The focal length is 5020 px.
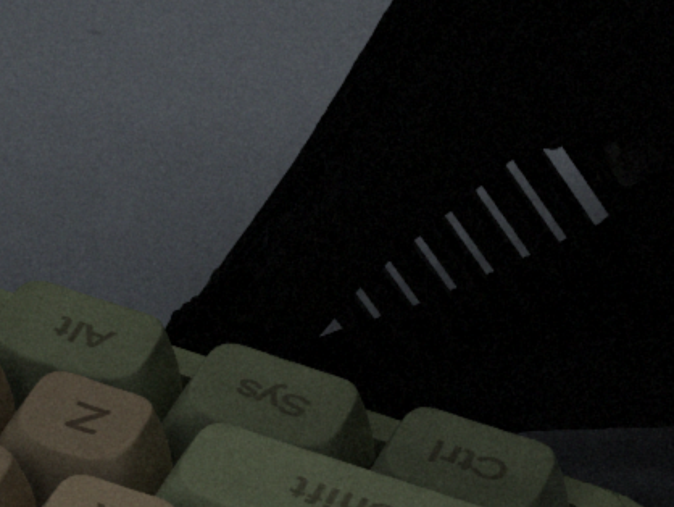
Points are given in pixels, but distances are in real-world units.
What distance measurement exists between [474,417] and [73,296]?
0.178 ft

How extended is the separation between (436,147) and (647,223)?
29mm

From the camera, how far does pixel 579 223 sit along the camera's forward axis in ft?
1.992

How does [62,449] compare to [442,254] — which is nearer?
[62,449]

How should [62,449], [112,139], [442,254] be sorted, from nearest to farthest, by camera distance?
[62,449] < [442,254] < [112,139]

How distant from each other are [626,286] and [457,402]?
25 mm

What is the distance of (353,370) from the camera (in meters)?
0.604

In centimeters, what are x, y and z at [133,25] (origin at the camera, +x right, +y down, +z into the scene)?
(-2.9, -3.2, 70.7)

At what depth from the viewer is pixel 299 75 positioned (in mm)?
704

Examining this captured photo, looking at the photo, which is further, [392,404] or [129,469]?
[392,404]

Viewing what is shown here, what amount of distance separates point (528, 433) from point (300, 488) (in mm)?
84

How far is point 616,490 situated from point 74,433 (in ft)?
0.311

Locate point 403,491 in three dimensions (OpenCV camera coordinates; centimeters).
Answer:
(0.7, 2.6, 55.5)

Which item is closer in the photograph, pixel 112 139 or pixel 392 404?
pixel 392 404

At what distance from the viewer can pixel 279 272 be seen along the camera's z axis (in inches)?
23.27

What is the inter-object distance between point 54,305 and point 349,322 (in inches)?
1.53

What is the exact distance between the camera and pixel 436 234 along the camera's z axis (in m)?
0.592

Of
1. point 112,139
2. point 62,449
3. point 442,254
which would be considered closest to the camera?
point 62,449

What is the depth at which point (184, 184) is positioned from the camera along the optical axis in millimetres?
670

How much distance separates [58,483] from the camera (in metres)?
0.552

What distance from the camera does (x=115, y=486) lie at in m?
0.544

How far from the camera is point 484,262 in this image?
2.190ft

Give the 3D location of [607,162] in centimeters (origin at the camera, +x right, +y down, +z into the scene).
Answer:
(3.1, -1.0, 57.5)
